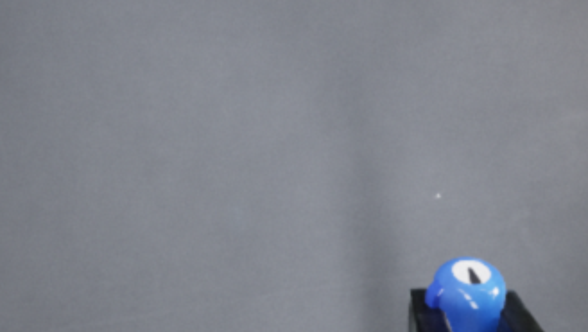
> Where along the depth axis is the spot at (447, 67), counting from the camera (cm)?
28 centimetres
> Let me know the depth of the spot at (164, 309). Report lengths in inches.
12 inches
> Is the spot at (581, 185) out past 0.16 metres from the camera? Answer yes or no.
yes
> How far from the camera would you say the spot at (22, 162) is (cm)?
30 centimetres
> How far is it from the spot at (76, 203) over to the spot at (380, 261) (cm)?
14 centimetres
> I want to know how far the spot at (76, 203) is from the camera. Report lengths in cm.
30 centimetres
